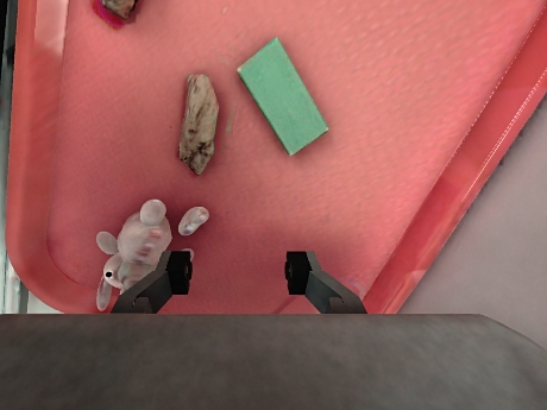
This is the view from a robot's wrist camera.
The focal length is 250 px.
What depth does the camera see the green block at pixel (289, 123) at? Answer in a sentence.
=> The distance between the lens and the green block is 6.2 inches.
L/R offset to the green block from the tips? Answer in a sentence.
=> Relative to the jaws, the side-to-side position of the green block is 1.3 inches right.
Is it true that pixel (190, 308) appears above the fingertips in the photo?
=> No.
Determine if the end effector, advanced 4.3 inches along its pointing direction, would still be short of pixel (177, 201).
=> No
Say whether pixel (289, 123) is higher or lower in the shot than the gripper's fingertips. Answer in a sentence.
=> In the shot, pixel (289, 123) appears higher than the gripper's fingertips.
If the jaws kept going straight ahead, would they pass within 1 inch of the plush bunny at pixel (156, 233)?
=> No
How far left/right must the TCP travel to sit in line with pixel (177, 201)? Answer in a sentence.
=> The arm's lateral step to align the jaws with pixel (177, 201) is 1.8 inches left.
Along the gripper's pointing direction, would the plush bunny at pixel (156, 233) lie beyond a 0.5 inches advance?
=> Yes
